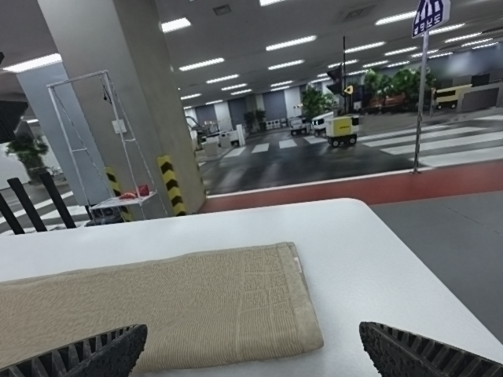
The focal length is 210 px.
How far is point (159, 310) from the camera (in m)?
0.233
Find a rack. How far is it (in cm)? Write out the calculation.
Pixel: (139, 201)
Opposite edges: (73, 164), (136, 139)
Size in the image = √((136 − 73)² + (164 − 139)²) = 68 px
Actual size ≈ 60.3 cm
Depth = focal length × actual size ÷ size in the image = 210 × 60.3 ÷ 68 = 186.2 cm
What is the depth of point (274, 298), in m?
0.212
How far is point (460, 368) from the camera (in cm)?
6.5
